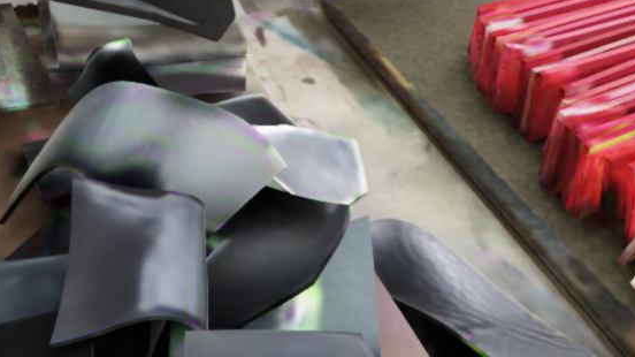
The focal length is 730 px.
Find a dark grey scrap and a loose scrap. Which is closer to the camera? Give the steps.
Dark grey scrap: at (151, 271), depth ≈ 16.7 cm
Loose scrap: at (4, 59), depth ≈ 25.4 cm
Comparison: 16.7 < 25.4
Closer: dark grey scrap
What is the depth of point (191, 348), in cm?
13.5
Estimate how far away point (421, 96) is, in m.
0.340
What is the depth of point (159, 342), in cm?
17.0
